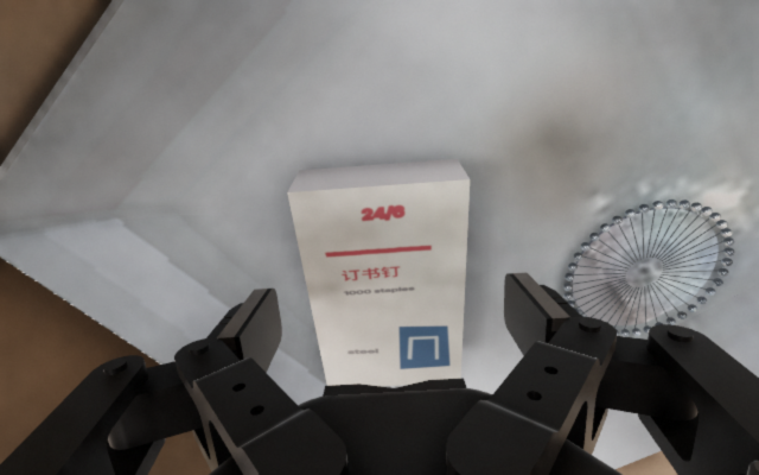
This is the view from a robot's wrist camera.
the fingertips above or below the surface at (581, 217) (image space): below
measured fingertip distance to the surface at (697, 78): 0.146 meters
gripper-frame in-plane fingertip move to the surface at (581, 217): right by 0.090 meters and up by 0.023 meters
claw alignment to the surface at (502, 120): right by 0.046 meters and up by 0.067 meters
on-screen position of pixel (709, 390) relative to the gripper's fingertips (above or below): below
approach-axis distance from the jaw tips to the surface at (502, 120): 0.027 meters
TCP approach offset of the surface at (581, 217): 0.037 meters
